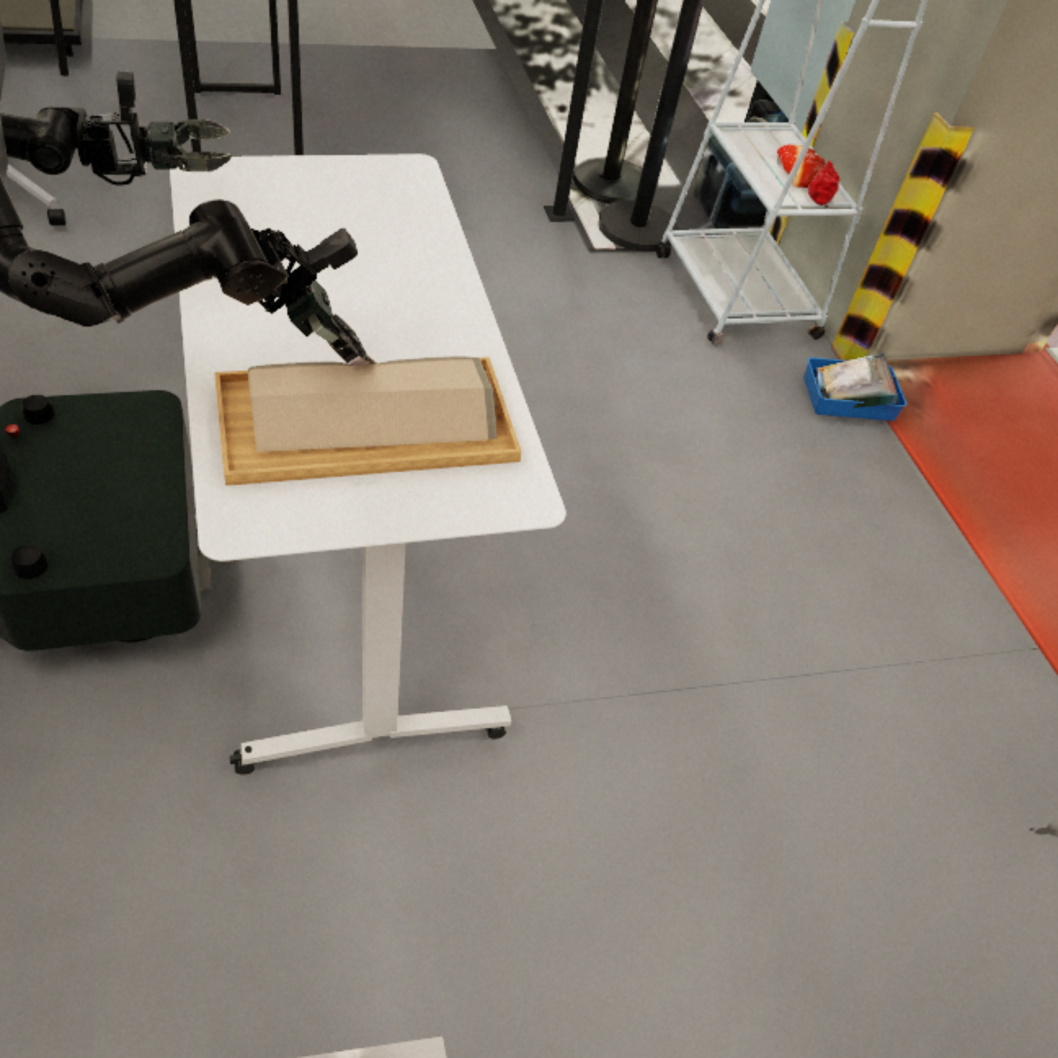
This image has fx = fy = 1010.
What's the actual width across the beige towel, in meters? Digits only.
0.16
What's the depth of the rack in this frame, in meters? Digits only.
3.20
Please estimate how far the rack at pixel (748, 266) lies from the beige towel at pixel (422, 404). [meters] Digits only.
1.88
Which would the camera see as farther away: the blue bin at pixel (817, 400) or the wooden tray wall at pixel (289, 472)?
blue bin
